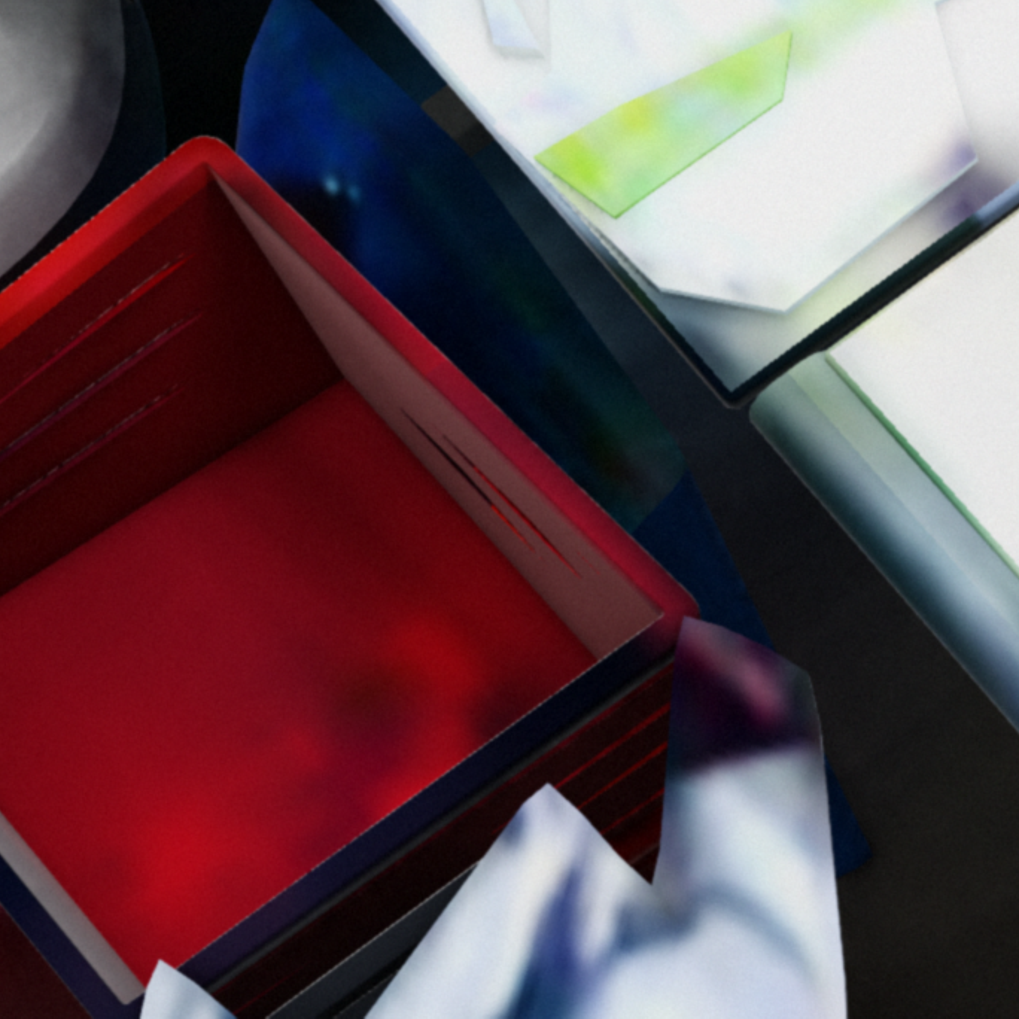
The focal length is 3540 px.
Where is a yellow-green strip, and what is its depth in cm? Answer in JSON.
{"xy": [677, 109], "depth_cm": 186.2}
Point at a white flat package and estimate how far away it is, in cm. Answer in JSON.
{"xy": [641, 12], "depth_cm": 189.3}
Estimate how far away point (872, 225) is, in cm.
181.0
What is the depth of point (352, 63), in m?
2.32
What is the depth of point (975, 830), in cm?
239.5
